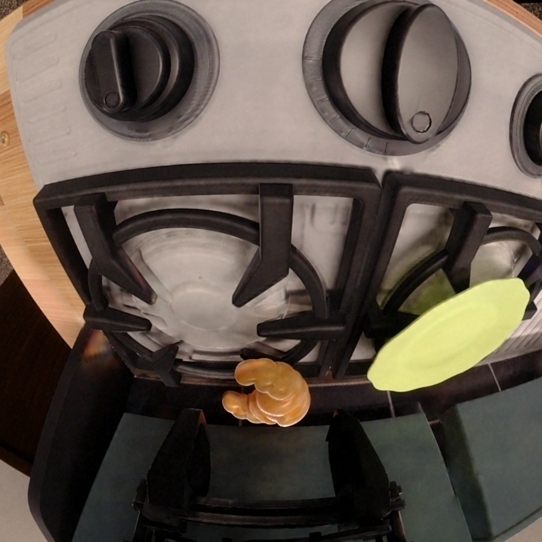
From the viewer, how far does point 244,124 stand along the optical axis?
7.8cm

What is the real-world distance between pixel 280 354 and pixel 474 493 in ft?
0.583

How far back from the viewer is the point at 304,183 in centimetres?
8.1

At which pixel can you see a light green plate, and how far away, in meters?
(428, 355), 0.129 meters

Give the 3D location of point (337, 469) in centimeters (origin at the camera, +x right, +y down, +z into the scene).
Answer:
(2.6, 7.7, 8.5)

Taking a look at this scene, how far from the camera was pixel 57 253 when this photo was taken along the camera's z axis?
98mm

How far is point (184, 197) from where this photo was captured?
9.5 centimetres

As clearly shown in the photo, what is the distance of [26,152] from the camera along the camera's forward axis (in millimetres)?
75

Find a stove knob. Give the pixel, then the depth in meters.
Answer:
[152,58], 0.051 meters

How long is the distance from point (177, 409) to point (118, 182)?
0.189 m

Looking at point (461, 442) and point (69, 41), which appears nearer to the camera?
point (69, 41)

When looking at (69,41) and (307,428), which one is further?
(307,428)

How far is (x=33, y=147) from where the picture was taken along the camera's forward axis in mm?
74

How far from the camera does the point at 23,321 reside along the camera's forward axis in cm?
41.7

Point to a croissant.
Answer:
(273, 392)

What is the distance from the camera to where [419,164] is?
0.278 feet

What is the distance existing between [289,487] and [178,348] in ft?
0.349

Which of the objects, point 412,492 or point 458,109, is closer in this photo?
point 458,109

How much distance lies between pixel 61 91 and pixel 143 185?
52 millimetres

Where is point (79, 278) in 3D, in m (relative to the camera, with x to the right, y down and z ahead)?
(-0.093, 0.004, 0.111)
